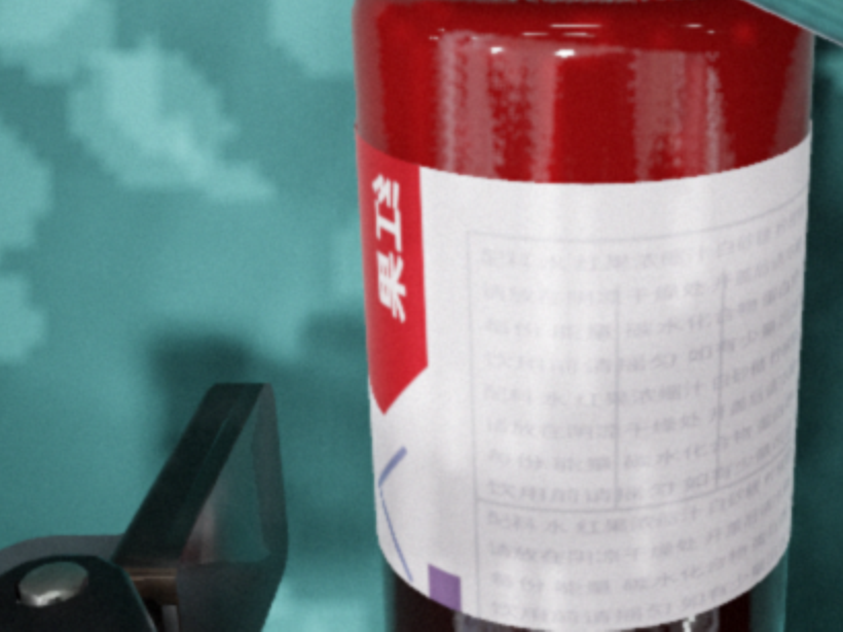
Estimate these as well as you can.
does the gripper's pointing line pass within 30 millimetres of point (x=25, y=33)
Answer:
no
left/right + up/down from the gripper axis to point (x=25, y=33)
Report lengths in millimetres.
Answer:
63 millimetres left, 41 millimetres up
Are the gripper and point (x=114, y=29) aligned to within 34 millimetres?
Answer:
no
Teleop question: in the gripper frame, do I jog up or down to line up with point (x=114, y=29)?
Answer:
up
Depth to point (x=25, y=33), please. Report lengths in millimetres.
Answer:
167 millimetres
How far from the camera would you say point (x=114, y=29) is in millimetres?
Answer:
167 millimetres
